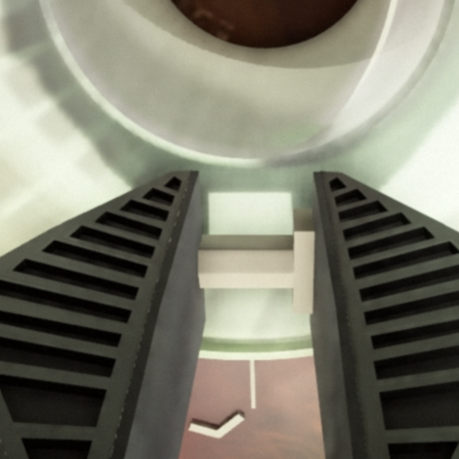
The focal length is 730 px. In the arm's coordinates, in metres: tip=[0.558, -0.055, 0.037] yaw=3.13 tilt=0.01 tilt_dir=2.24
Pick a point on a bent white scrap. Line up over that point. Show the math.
Bent white scrap: at (219, 430)
Spot straight below the gripper: (258, 214)
Error right in the picture ≈ -0.016 m
Error up in the picture ≈ -0.126 m
Picture right, in the arm's axes = (cos(yaw), sin(yaw)) = (cos(3.13), sin(3.13)) = (-1.000, 0.012)
Picture up, in the arm's axes = (-sin(yaw), cos(yaw)) = (-0.012, -1.000)
Move = error right × picture right + error up × picture up = -0.016 × (-1.000, 0.012) + (-0.126) × (-0.012, -1.000) = (0.018, 0.126) m
New position = tip + move = (0.558, -0.055) + (0.018, 0.126) = (0.576, 0.071) m
Length of the move = √(0.018² + 0.126²) = 0.127 m
Lined up already (within 0.02 m)? 0.127 ≥ 0.02, so no
